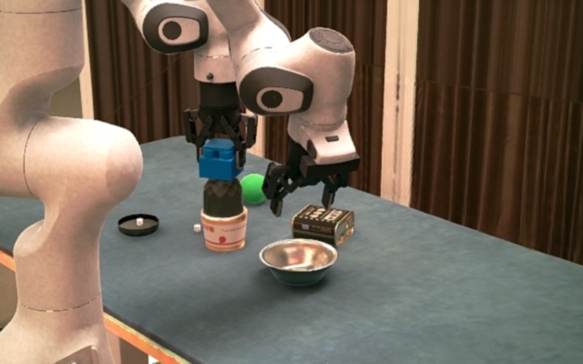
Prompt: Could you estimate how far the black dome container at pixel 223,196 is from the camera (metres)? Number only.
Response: 1.81

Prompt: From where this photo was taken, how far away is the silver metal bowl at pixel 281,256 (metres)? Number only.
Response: 1.78

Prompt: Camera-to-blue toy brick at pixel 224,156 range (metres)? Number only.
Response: 1.79

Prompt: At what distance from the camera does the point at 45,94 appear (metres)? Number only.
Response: 1.24

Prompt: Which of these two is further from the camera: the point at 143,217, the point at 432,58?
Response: point at 432,58

